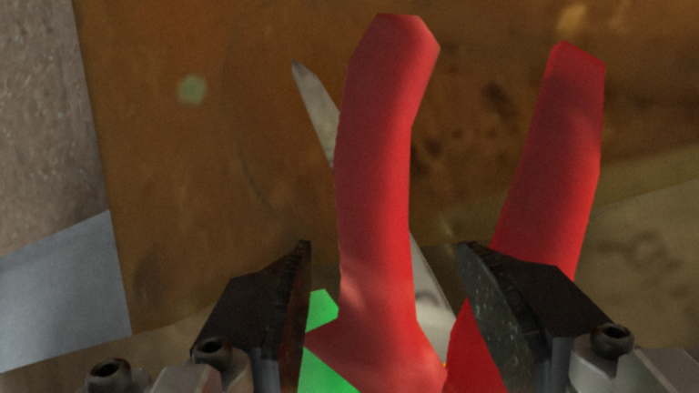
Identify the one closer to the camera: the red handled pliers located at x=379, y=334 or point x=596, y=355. Point x=596, y=355.
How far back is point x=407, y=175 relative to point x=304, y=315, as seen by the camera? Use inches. 1.8 inches.
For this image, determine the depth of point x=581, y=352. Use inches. 2.6 inches.
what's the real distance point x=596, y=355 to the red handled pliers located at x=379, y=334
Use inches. 3.5 inches.
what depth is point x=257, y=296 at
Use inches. 3.5 inches.
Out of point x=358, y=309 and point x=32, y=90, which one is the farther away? Point x=32, y=90.
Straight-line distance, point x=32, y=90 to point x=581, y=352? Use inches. 43.8 inches.
